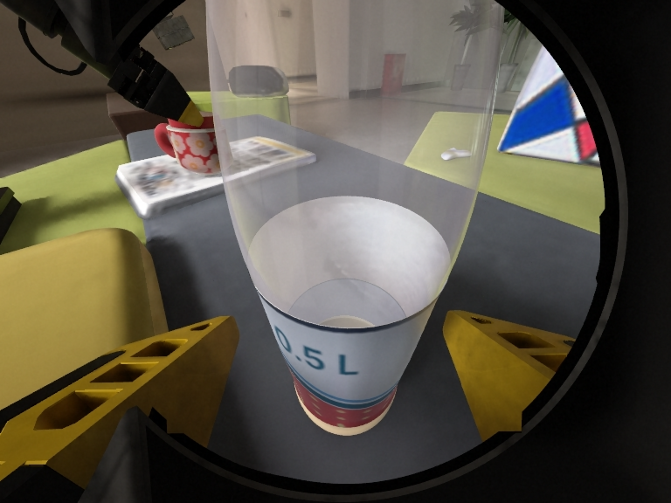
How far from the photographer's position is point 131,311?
163mm

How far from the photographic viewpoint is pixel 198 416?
74 millimetres

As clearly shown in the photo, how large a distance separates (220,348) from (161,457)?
0.289ft

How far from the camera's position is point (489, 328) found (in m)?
0.077

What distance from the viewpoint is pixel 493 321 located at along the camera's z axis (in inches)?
3.23

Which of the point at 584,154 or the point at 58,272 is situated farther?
the point at 584,154

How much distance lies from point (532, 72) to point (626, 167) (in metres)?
0.622

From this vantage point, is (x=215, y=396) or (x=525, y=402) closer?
(x=525, y=402)

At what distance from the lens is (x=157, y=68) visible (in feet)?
0.917

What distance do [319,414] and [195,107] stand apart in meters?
0.406

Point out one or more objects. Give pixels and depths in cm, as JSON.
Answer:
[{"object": "clear water bottle", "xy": [351, 155], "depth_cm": 3.0}]

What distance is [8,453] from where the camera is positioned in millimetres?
38

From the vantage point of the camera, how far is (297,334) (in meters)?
0.061

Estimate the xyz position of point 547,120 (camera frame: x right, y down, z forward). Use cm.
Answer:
(41.1, -25.5, 42.9)

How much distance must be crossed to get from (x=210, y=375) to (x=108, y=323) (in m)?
0.130

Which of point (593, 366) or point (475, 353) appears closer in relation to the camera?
point (593, 366)

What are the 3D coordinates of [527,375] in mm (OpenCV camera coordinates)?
(50, 33, 58)

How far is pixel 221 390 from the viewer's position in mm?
88
